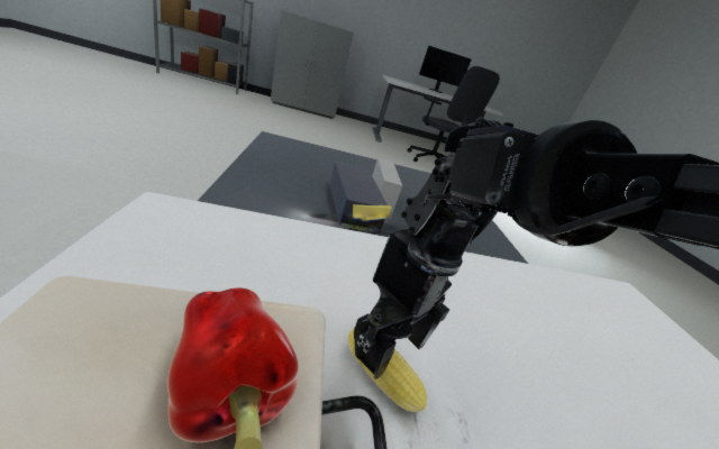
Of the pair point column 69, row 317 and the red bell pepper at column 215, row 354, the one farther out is point column 69, row 317.
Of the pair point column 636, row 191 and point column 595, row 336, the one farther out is point column 595, row 336.
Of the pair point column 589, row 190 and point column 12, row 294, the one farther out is point column 12, row 294.
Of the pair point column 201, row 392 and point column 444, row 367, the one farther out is point column 444, row 367.
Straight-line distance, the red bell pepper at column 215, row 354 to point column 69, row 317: 105 mm.
